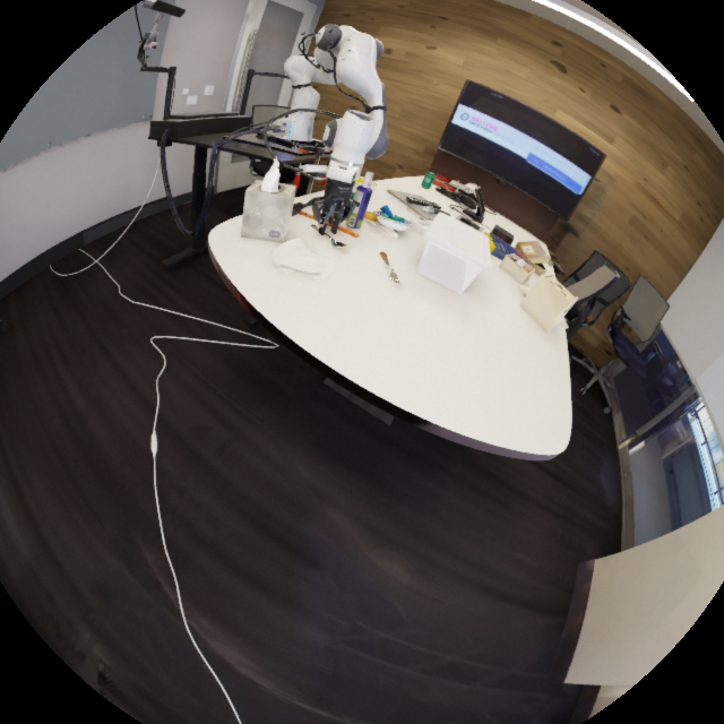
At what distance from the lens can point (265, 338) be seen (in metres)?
1.455

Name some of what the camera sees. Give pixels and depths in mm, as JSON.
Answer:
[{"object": "grey tissue box", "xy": [274, 215], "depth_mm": 632}, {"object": "beige box", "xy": [553, 303], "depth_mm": 786}, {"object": "loose tissue", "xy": [300, 256], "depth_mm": 653}, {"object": "chair", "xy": [601, 275], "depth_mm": 1313}, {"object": "white plastic box", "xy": [442, 258], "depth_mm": 728}, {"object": "small cream box", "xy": [515, 270], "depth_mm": 1030}]

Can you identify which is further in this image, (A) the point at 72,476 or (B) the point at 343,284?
(A) the point at 72,476

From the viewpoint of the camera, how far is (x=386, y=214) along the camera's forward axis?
957mm

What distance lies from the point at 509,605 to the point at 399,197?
1.979 meters

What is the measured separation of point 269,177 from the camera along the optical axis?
0.574 metres

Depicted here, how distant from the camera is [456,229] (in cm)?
83.2

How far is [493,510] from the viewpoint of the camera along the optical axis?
1.172 metres

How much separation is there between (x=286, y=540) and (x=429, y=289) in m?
0.954

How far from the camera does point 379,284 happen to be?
68.8cm

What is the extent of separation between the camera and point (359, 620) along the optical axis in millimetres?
744

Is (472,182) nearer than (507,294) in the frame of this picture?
No

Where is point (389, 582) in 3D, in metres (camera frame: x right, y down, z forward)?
(0.103, 0.820, 0.869)

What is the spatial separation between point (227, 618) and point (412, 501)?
33.83 inches

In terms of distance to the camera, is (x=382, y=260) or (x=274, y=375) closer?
(x=382, y=260)

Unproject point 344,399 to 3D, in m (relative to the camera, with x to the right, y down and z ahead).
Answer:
(-0.082, 0.178, 1.359)

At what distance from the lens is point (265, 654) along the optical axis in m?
0.575

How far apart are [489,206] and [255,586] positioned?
2.867m
